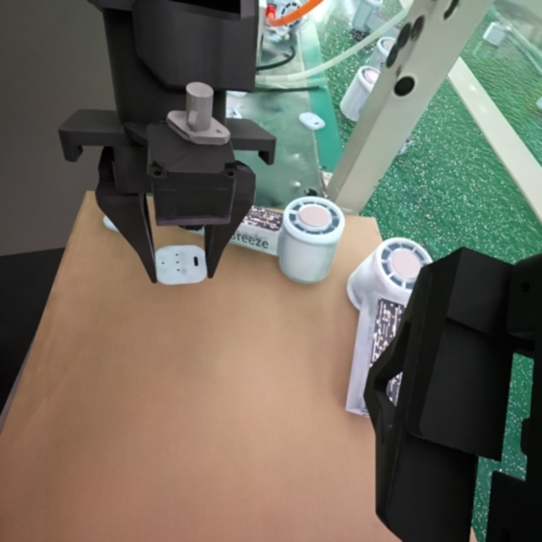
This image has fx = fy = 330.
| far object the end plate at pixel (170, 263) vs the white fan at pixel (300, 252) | the white fan |
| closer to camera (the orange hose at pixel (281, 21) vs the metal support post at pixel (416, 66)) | the metal support post |
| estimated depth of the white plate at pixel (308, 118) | 48.9 centimetres |
